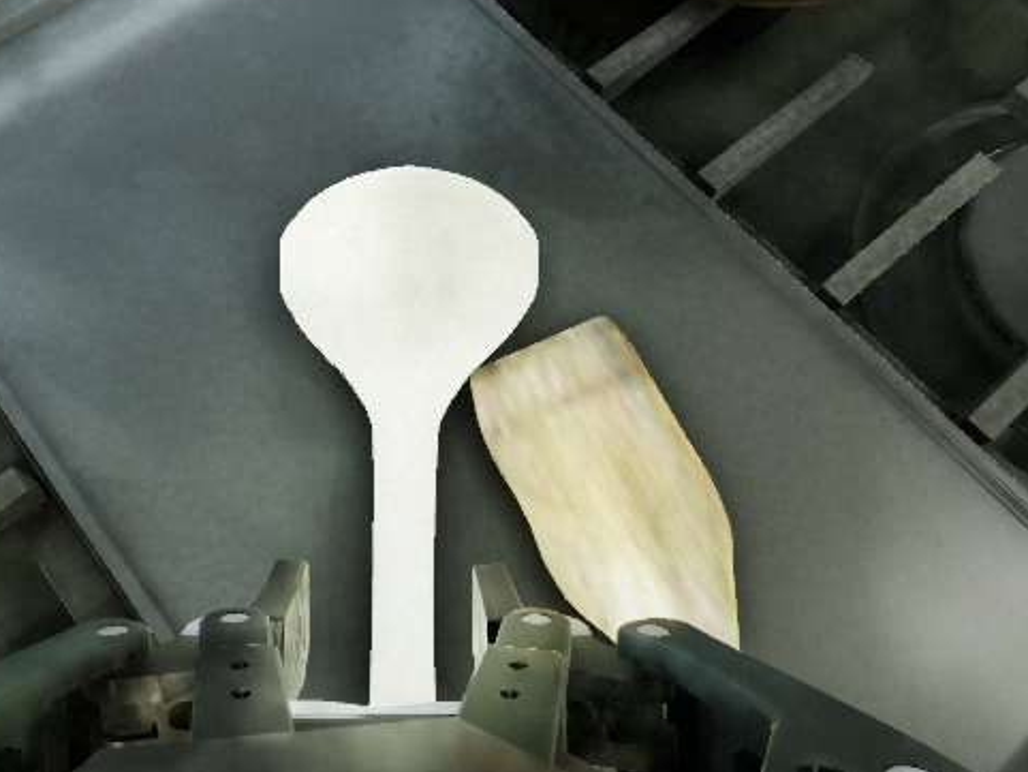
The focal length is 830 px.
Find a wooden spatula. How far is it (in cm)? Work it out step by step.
Position in the image: (595, 448)
Endpoints: (536, 544), (700, 462)
Span in the image = sqrt((700 - 536)^2 + (544 - 462)^2) = 183 px
True span: about 5.6 cm
Distance = focal length * true span / span in the image = 830 * 5.6 / 183 = 25.4 cm
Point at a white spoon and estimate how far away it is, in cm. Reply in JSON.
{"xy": [449, 289], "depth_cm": 27.5}
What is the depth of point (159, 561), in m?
0.250
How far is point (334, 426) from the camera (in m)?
0.265
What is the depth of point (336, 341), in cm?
26.4
